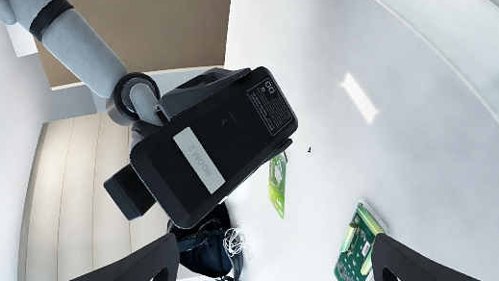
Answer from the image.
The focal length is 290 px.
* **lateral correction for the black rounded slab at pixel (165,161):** left
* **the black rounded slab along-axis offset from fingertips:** 5 cm
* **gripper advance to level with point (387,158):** 13 cm
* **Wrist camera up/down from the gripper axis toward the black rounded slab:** up
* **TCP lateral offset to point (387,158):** 10 cm right
